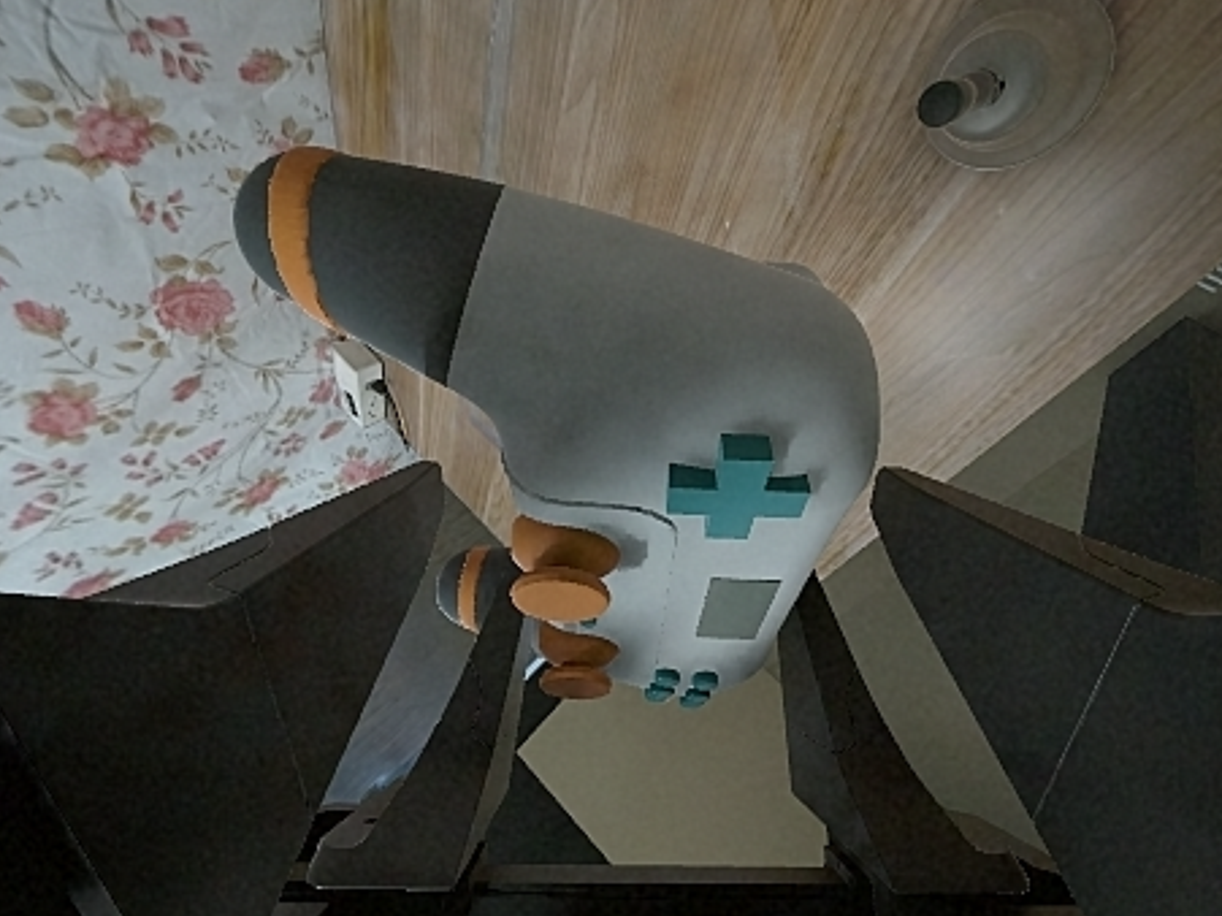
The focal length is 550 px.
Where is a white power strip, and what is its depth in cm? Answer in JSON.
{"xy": [364, 375], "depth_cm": 85.5}
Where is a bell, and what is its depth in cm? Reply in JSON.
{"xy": [1028, 77], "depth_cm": 22.2}
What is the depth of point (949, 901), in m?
0.109
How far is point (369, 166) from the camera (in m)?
0.084
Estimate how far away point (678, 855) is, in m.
1.629
